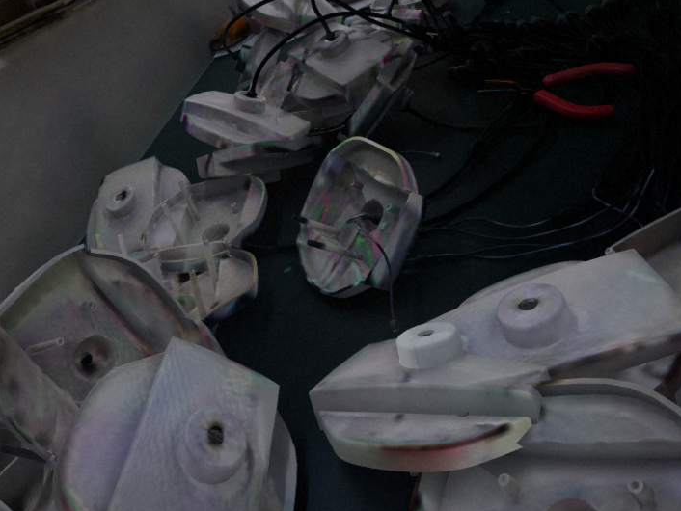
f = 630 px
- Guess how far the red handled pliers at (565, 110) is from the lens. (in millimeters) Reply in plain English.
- 503 millimetres.
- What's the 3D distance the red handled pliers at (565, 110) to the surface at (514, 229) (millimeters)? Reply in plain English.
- That's roughly 140 millimetres.
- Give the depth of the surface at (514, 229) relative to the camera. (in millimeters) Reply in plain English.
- The surface at (514, 229) sits about 423 millimetres away.
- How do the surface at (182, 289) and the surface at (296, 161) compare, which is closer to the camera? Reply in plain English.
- Looks like the surface at (182, 289).
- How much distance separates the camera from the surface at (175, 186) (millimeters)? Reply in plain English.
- Approximately 564 millimetres.
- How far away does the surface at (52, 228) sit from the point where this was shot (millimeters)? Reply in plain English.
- Its depth is about 610 millimetres.
